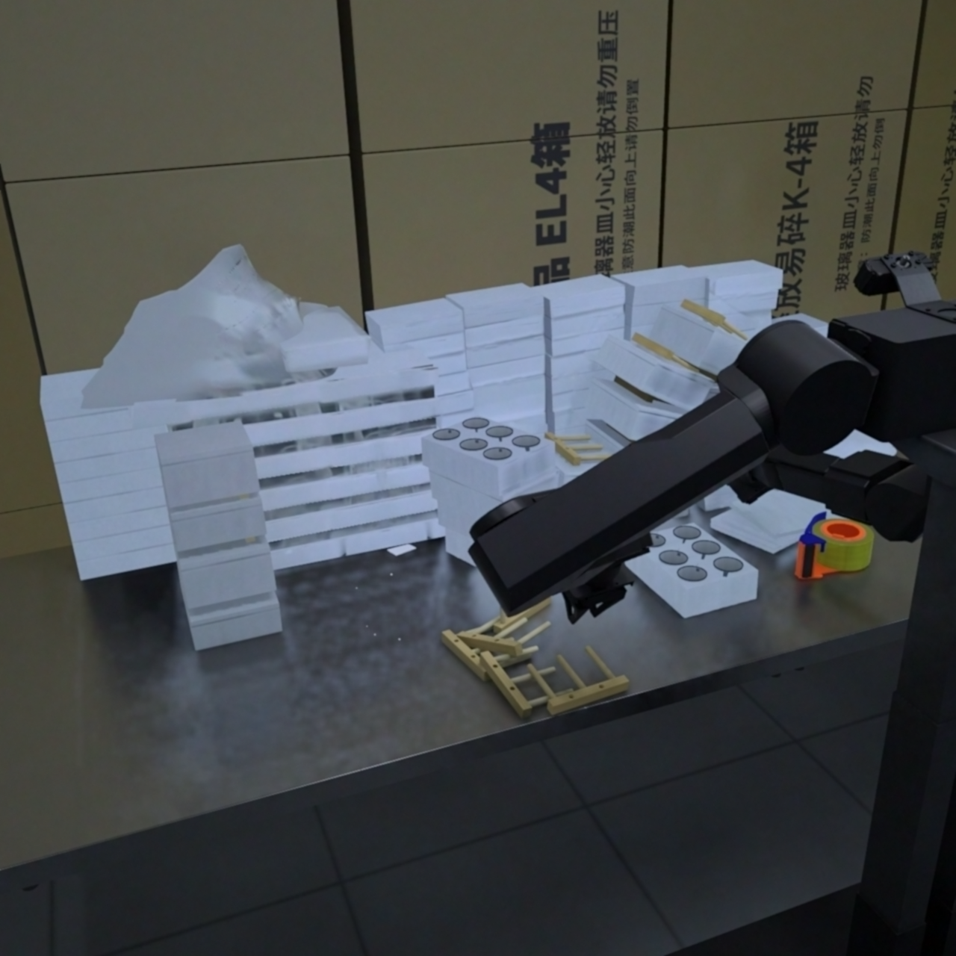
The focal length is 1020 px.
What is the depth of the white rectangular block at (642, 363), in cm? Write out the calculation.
True size ≈ 24.2 cm
Edges: (604, 342), (706, 397)
Size in the image = √((706 − 604)² + (397 − 342)²) = 116 px
Depth = focal length × true size / size in the image = 1020 × 24.2 / 116 = 212.8 cm
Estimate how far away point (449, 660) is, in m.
1.649
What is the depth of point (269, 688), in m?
1.596
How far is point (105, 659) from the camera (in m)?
1.686
